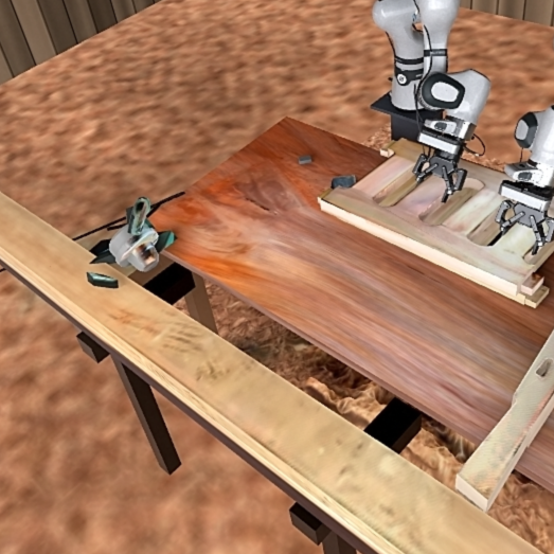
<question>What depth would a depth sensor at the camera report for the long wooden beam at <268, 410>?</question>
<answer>About 5.4 feet.</answer>
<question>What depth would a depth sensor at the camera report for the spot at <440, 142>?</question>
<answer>About 6.3 feet.</answer>
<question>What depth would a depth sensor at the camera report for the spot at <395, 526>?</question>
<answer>About 4.6 feet.</answer>
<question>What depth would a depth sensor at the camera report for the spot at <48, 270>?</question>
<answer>About 7.0 feet.</answer>
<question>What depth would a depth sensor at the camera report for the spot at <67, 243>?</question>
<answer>About 7.2 feet.</answer>
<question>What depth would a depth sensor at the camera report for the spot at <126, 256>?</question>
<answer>About 6.6 feet.</answer>
